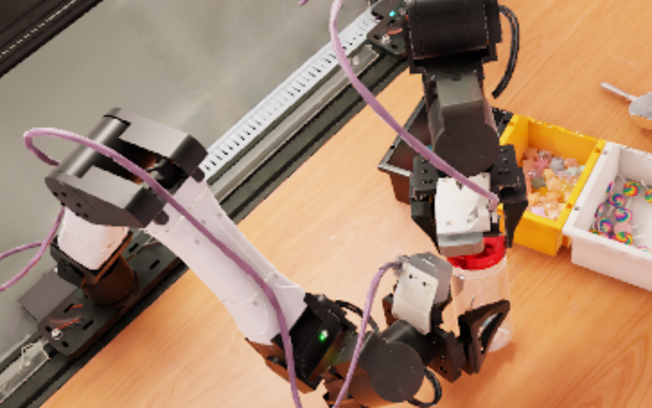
The orange bin @ (516, 130) sits 1.17 m from the camera.
The spot at pixel (568, 42) sits 1.34 m from the camera.
The spot at pixel (352, 42) sits 1.42 m from the camera.
